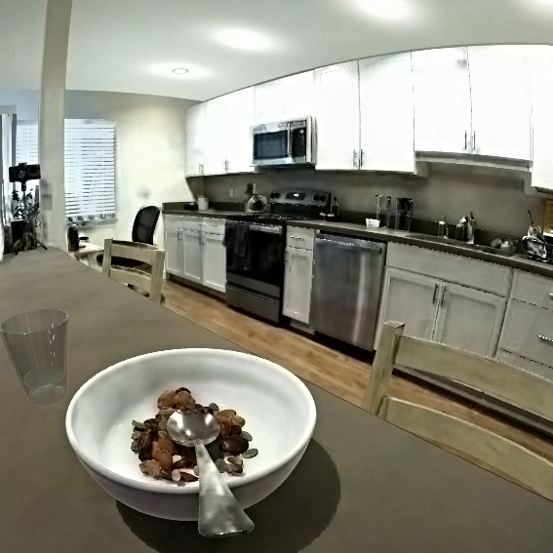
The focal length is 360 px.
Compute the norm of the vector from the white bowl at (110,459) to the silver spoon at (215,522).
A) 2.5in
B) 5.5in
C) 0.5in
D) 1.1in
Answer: B
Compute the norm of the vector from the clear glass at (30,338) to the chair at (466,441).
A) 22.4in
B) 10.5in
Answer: A
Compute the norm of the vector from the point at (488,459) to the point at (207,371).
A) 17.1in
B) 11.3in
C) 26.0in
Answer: A
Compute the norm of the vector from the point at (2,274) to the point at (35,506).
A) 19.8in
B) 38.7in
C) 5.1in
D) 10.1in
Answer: B
